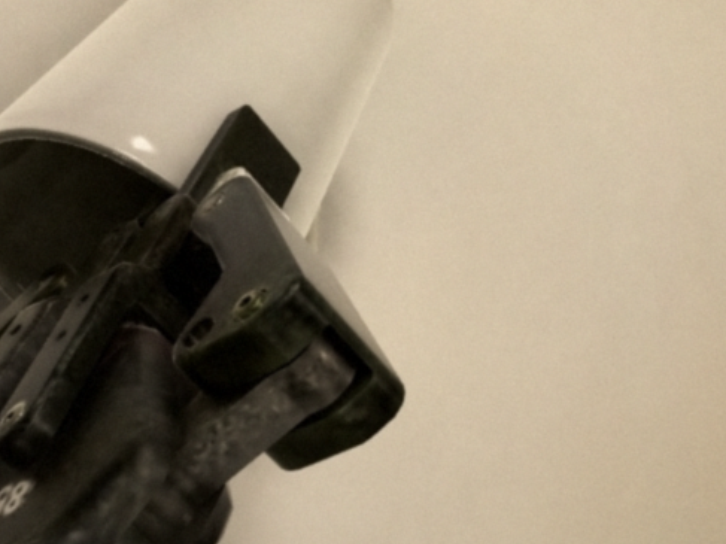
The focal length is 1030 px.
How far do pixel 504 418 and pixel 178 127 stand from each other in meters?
0.202

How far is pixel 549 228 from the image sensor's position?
1.389 feet

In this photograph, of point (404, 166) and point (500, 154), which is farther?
point (500, 154)

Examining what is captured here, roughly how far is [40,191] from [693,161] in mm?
326

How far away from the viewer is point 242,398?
5.78 inches

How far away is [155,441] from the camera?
0.146 m

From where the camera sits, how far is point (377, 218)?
0.372 m

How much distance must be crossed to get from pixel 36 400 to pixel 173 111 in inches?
3.56

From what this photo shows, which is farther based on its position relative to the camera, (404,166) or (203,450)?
(404,166)

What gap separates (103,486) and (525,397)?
0.270 m

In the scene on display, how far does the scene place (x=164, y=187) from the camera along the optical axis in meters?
0.219

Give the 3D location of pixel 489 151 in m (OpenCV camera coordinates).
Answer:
(0.051, -0.048, 0.414)

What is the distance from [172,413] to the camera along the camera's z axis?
154 mm

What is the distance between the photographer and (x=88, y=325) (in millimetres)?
172

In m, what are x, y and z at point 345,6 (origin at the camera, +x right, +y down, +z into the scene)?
(-0.005, -0.075, 0.287)

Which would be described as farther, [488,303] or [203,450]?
[488,303]

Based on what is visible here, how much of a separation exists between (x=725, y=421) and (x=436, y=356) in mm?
161

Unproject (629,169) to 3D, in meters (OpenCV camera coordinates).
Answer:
(0.119, -0.046, 0.463)

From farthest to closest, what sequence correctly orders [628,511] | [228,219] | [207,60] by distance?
[628,511] > [207,60] > [228,219]

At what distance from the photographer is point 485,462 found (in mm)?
374

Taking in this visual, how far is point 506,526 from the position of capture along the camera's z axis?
14.68 inches

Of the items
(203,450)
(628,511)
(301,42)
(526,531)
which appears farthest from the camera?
(628,511)

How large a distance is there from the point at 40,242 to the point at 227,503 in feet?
0.502
